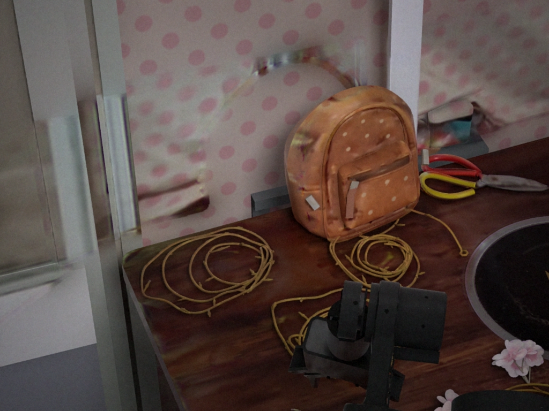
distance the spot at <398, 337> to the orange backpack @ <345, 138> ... 2.2 ft
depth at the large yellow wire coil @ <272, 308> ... 6.1 ft
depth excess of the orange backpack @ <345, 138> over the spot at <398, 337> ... 2.1 ft
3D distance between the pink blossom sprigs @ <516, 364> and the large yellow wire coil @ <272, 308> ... 1.1 ft
